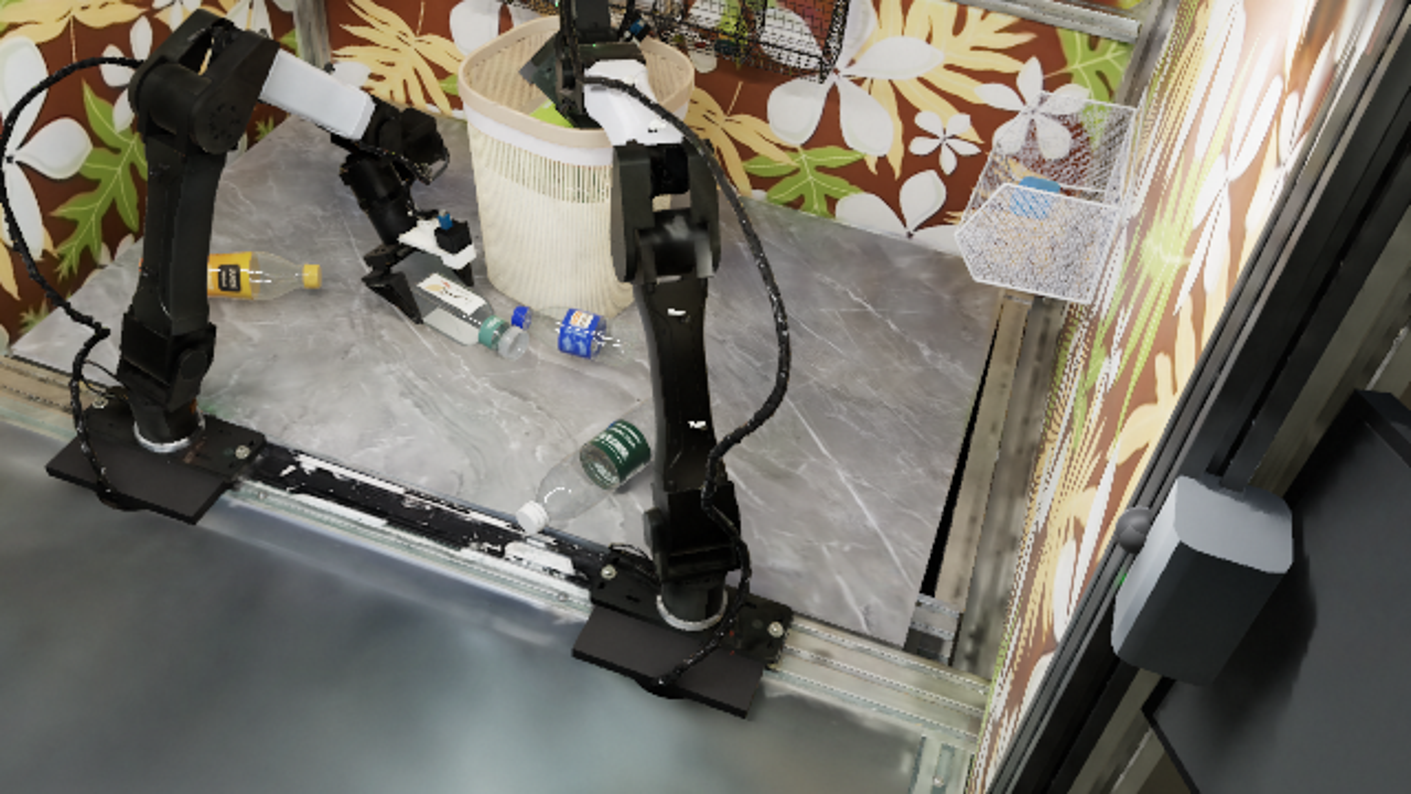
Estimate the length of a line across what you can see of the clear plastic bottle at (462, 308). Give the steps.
True span ≈ 6.6 cm
Edges: (446, 337), (472, 291)
Span in pixels = √((472 - 446)² + (337 - 291)²) = 53 px
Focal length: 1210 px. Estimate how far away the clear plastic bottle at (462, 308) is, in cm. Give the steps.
Distance from the camera = focal length × true span / span in pixels = 1210 × 6.6 / 53 = 150.7 cm
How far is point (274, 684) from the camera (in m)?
1.14
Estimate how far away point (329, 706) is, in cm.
112.4
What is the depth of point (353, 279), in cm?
158.2
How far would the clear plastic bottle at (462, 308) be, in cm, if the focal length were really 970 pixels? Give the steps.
Distance from the camera = focal length × true span / span in pixels = 970 × 6.6 / 53 = 120.8 cm
